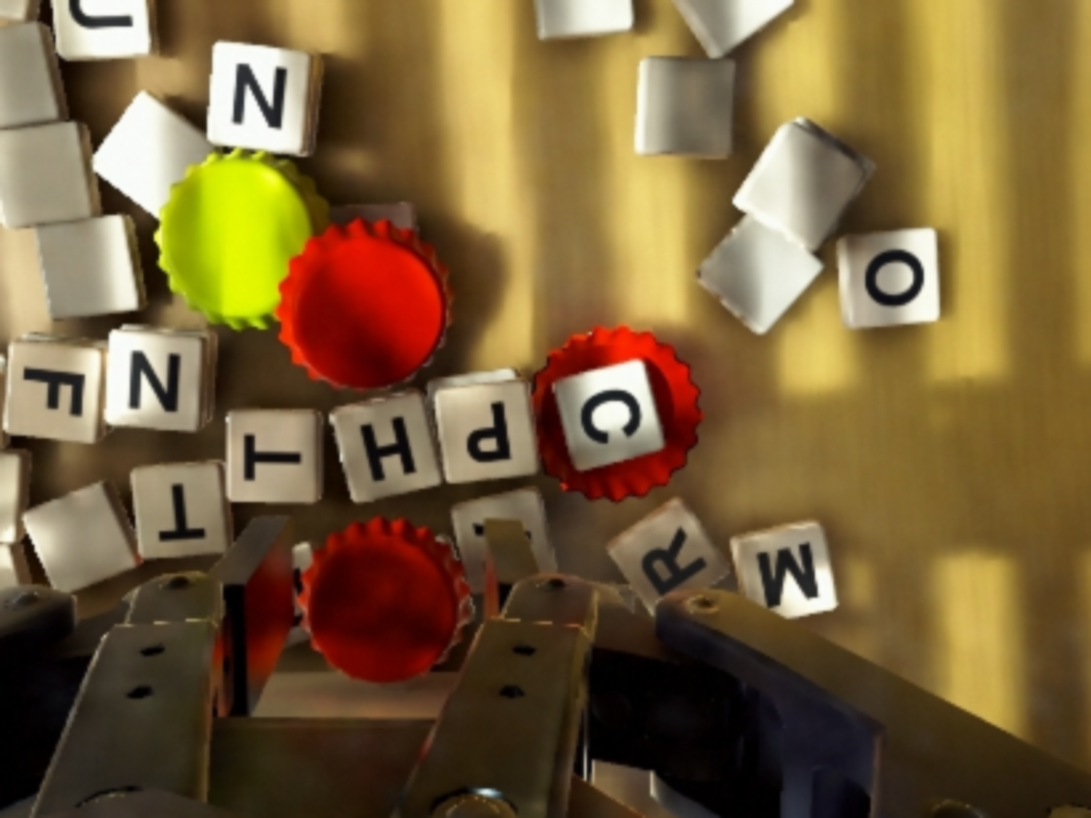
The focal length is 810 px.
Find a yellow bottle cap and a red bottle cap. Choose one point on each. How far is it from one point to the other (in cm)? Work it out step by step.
Yellow bottle cap: at (240, 264), depth ≈ 15.3 cm
Red bottle cap: at (370, 620), depth ≈ 15.9 cm
Difference across the image ≈ 7.3 cm
Depth difference = 15.9 - 15.3 = 0.6 cm
Distance = sqrt(difference across the image^2 + depth difference^2) = sqrt(7.3^2 + 0.6^2) = 7.3 cm
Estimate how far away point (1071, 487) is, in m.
0.169
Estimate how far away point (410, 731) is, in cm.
8.2
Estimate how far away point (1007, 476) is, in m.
0.169
